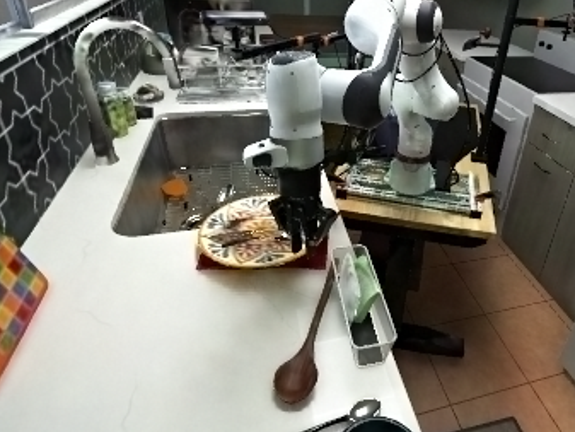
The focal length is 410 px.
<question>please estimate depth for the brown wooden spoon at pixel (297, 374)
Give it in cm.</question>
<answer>About 68cm.</answer>
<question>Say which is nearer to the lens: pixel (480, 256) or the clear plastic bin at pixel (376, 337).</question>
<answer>Pretty sure it's the clear plastic bin at pixel (376, 337).</answer>
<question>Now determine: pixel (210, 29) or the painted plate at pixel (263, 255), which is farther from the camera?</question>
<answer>Looks like pixel (210, 29).</answer>
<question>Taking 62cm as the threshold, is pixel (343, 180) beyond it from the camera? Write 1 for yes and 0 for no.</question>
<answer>1</answer>
